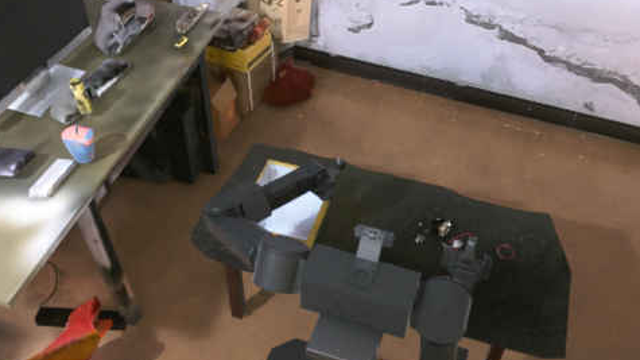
Estimate how far from the lens the router at (x=4, y=161) is.

194 cm

Taking 110 cm as the threshold, is the blue pink cup at (x=84, y=140) beyond it from the camera? (Y/N)

Y

The blue pink cup at (x=84, y=140) is how far from point (x=407, y=294)?

108 cm

